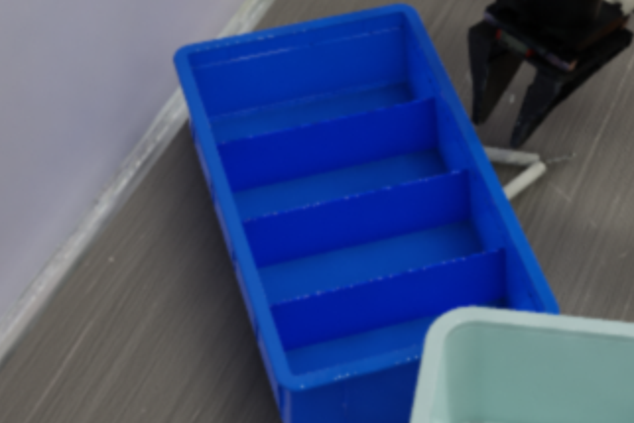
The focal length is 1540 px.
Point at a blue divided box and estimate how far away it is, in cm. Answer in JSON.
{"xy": [290, 124], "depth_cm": 126.3}
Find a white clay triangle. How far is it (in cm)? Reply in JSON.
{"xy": [508, 156], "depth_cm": 124.8}
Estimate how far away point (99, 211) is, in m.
1.246
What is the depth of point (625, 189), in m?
1.243
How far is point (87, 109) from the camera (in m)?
1.190
